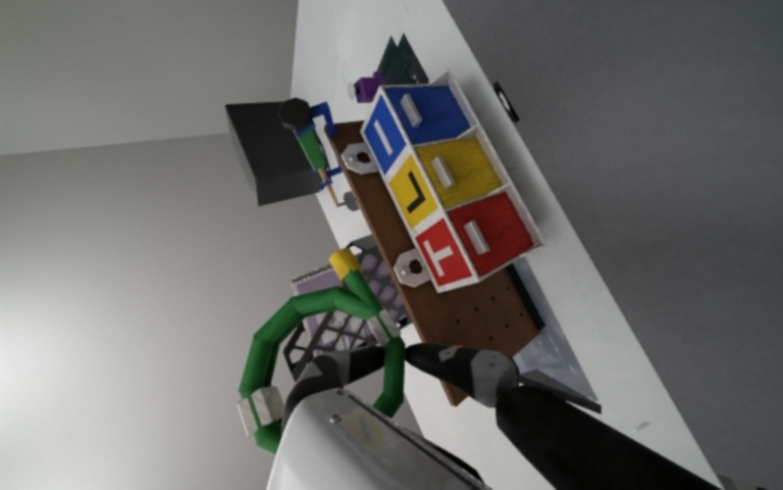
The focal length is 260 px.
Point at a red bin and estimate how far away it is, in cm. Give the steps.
Position in the image: (488, 226)
Endpoints: (477, 201), (506, 260)
Size in pixels = √((506 − 477)² + (260 − 201)²) = 66 px
Actual size ≈ 7.1 cm
Depth = focal length × actual size ÷ size in pixels = 260 × 7.1 ÷ 66 = 28.0 cm
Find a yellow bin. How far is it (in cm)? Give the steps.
Position in the image: (451, 162)
Endpoints: (446, 143), (474, 199)
Size in pixels = √((474 − 446)² + (199 − 143)²) = 63 px
Actual size ≈ 7.2 cm
Depth = focal length × actual size ÷ size in pixels = 260 × 7.2 ÷ 63 = 29.7 cm
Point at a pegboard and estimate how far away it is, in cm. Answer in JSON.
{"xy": [504, 330], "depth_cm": 35.0}
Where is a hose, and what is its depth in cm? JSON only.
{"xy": [259, 362], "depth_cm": 13.8}
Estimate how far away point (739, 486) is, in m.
0.839
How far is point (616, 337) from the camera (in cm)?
30.6
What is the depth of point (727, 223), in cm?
21.1
